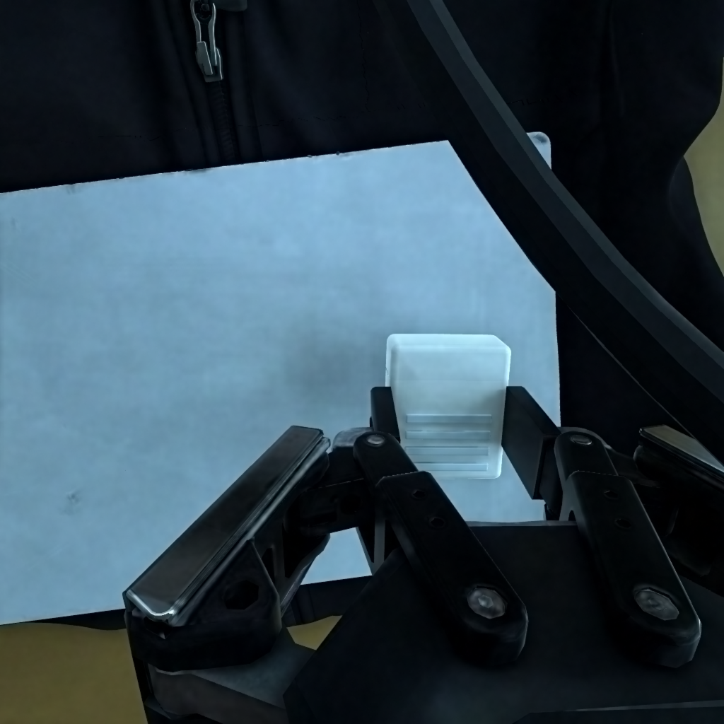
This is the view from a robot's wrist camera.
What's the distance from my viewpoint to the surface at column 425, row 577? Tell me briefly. Estimated at 77mm.
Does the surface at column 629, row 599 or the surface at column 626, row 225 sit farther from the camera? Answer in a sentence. I think the surface at column 626, row 225.
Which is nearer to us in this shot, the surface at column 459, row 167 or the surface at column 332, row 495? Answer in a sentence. The surface at column 332, row 495 is closer.
